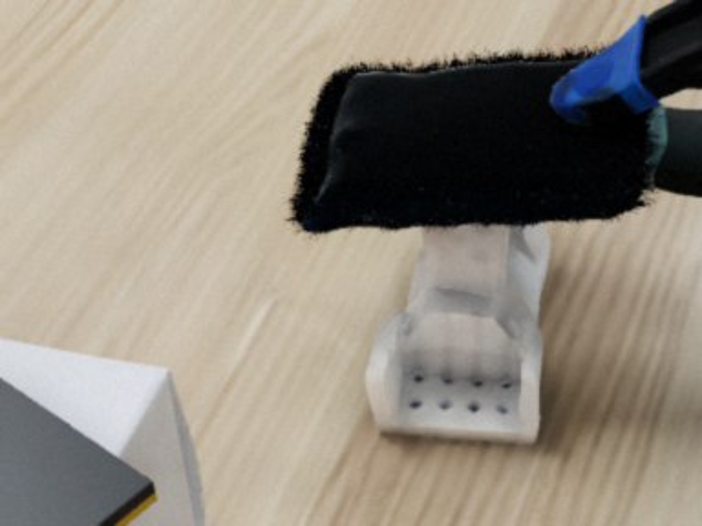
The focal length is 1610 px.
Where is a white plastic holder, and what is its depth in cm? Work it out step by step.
Pixel: (474, 309)
Edge pixels: (382, 323), (540, 334)
Apparent size = sqrt((540 - 382)**2 + (334 - 323)**2) = 158 px
Real size ~ 4.4 cm
Distance = focal length * real size / apparent size = 1610 * 4.4 / 158 = 44.8 cm
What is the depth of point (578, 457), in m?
0.442
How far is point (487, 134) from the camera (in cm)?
43.9
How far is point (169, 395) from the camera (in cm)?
36.2
